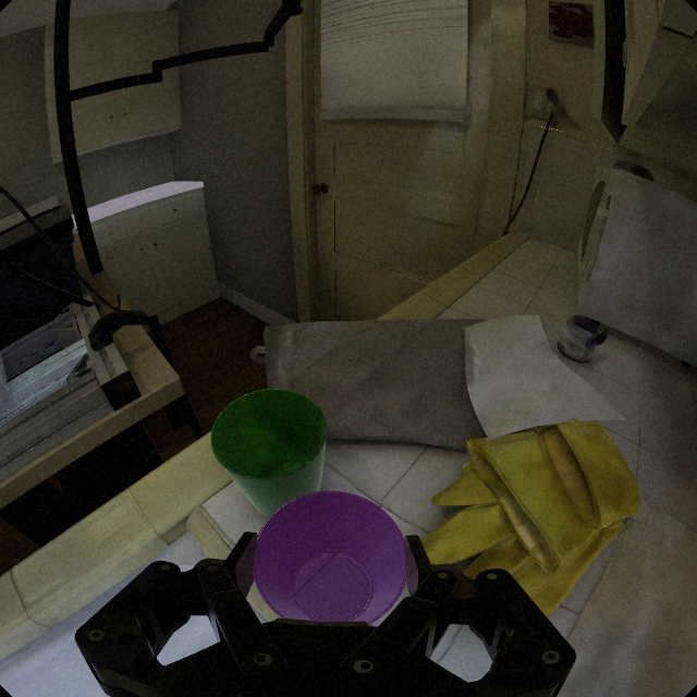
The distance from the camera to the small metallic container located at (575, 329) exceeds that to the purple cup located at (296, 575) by 18 cm.
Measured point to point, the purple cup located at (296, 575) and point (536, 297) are 58 cm apart.
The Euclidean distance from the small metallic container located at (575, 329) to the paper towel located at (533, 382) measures 16 cm.
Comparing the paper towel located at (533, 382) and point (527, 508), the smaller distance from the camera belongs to point (527, 508).
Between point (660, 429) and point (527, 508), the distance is 29 cm.
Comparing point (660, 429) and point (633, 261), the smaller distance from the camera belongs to point (660, 429).
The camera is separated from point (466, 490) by 21 cm.
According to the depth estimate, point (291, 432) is 26 cm from the camera.
